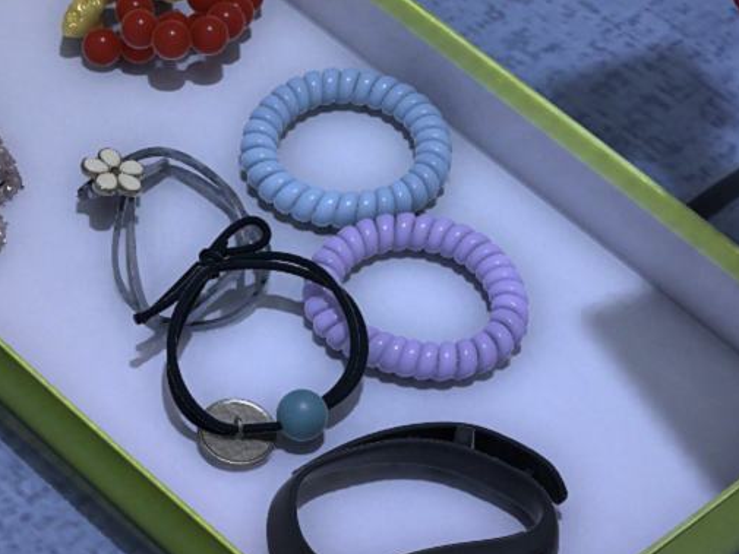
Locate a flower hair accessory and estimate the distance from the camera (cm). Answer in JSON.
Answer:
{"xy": [123, 174], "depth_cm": 81.0}

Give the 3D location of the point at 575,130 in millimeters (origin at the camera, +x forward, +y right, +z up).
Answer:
(809, 52, 37)

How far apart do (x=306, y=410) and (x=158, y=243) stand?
0.249 feet

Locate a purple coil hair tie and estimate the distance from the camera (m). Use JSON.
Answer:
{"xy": [495, 341], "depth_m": 0.789}

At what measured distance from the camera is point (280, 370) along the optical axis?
788mm

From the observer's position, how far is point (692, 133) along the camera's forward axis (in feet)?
2.811

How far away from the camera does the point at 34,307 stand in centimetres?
79.6

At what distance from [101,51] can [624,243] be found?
14.8cm

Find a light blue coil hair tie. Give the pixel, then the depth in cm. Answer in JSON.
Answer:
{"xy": [439, 148], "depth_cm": 83.1}

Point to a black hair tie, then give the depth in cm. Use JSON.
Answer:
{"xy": [230, 423], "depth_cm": 76.9}

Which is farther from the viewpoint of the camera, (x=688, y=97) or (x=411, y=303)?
(x=688, y=97)

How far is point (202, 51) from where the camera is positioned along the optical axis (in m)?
0.845

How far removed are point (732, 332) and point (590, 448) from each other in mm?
52

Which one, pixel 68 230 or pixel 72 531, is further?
pixel 68 230

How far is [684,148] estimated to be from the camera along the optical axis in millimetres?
853

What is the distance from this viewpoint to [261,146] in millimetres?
828

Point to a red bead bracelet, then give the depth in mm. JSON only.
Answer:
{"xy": [209, 34], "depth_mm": 843}

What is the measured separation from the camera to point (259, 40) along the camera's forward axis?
869mm

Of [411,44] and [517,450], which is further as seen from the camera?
[411,44]

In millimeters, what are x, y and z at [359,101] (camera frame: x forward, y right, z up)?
(849, -3, 46)

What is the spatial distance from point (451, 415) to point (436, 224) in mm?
56

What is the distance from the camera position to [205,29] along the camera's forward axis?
843 mm
